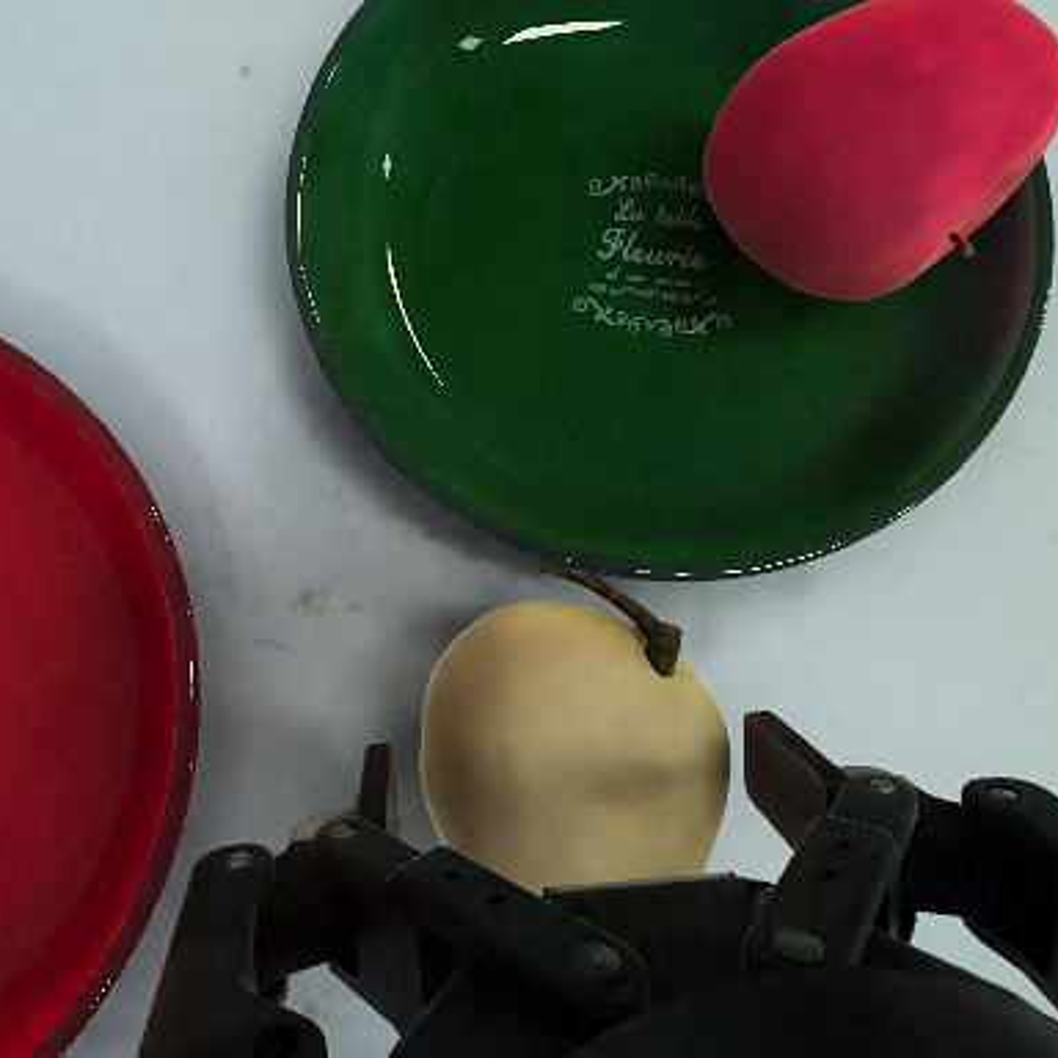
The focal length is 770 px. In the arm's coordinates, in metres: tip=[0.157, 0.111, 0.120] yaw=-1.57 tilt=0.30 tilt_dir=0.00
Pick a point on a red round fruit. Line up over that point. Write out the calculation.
Red round fruit: at (833, 196)
Where the gripper would land: (541, 732)
Gap right in the image: about 0.079 m
Gap up in the image: about 0.131 m
Image right, in the arm's axes = (cos(yaw), sin(yaw)) = (cos(-1.57), sin(-1.57)) = (0.001, -1.000)
Image up, in the arm's axes = (-sin(yaw), cos(yaw)) = (1.000, 0.001)
Move = gap right * image right + gap up * image up = 0.079 * (0.001, -1.000) + 0.131 * (1.000, 0.001) = (0.131, -0.079) m
Target = tip + move = (0.157, 0.111) + (0.131, -0.079) = (0.288, 0.032) m
Distance to move = sqrt(0.131^2 + (-0.079)^2) = 0.153 m
Lined up already (within 0.02 m)? 0.153 >= 0.02, so no
